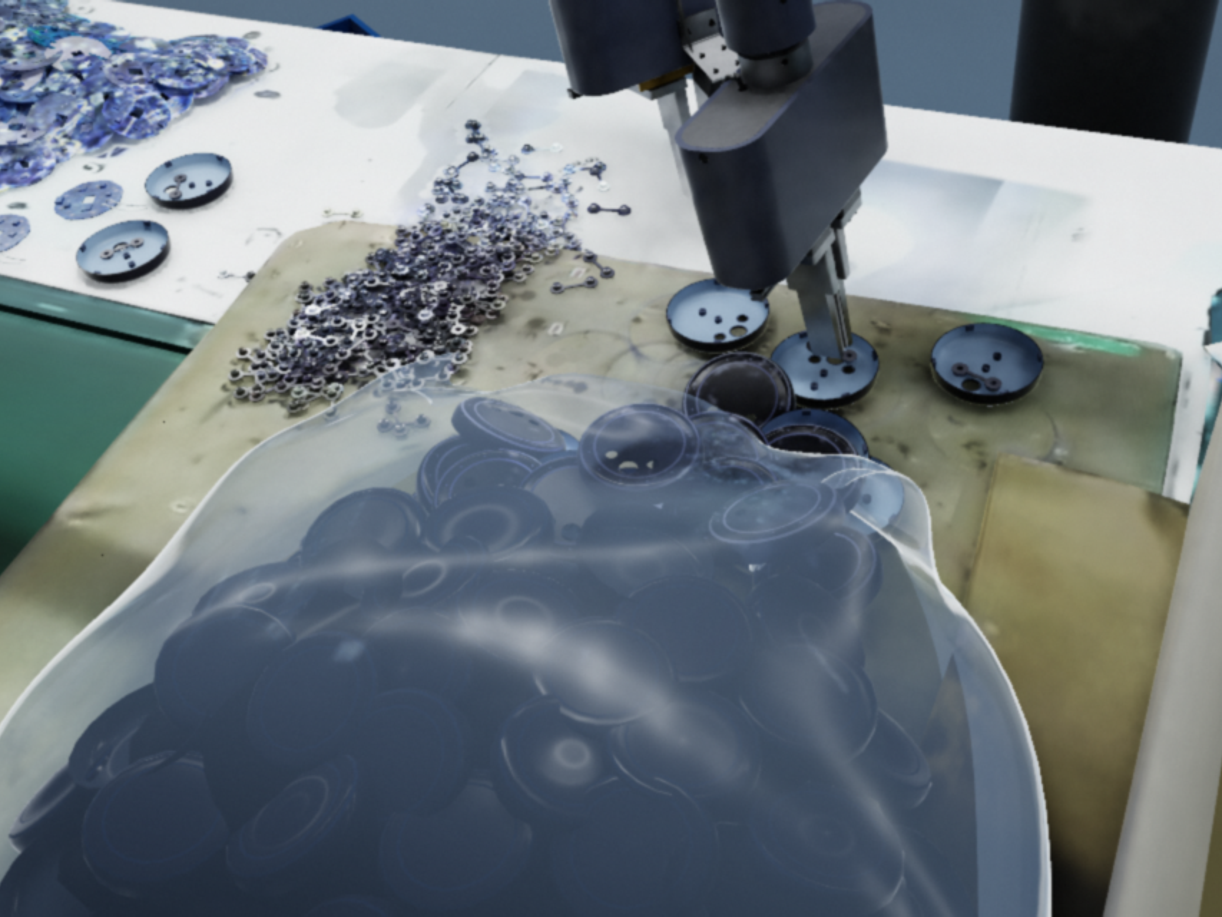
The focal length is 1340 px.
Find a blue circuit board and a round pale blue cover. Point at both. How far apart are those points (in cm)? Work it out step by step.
Blue circuit board: pixel (106, 192), depth ~ 102.7 cm
Round pale blue cover: pixel (123, 271), depth ~ 93.7 cm
Gap across the image ~ 8.9 cm
Depth gap = 102.7 - 93.7 = 9.0 cm
Total distance = sqrt(gap across the image**2 + depth gap**2) = sqrt(8.9**2 + 9.0**2) = 12.7 cm
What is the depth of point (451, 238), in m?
0.922
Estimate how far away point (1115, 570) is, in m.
0.683
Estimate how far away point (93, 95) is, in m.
1.096
